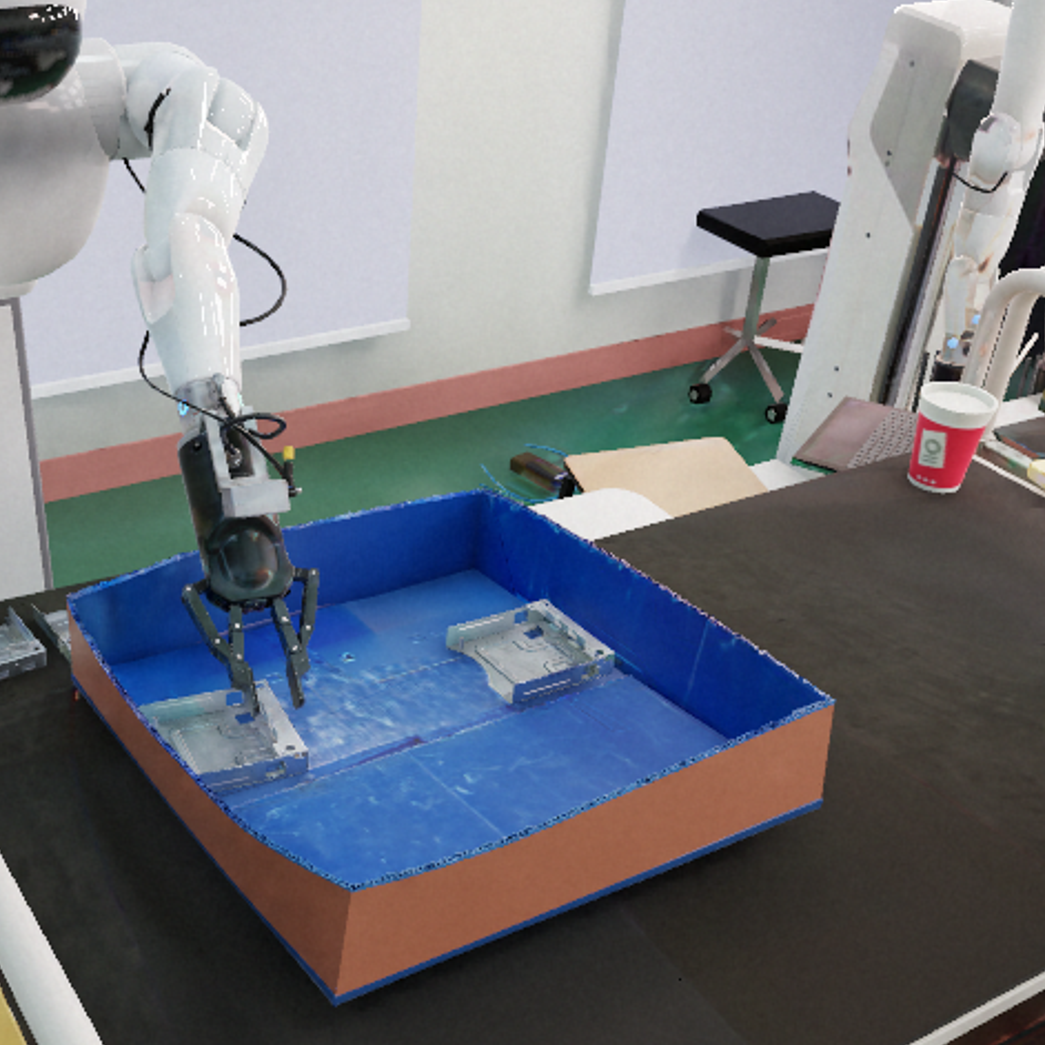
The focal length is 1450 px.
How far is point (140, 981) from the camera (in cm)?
102.6
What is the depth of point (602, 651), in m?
1.321
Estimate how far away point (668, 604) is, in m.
1.275
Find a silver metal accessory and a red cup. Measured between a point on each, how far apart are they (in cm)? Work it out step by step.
Silver metal accessory: pixel (549, 668), depth ≈ 133.1 cm
Red cup: pixel (948, 424), depth ≈ 164.9 cm
Difference across the image ≈ 56.3 cm
Depth difference = 164.9 - 133.1 = 31.8 cm
Distance = √(difference across the image² + depth difference²) = √(56.3² + 31.8²) = 64.7 cm
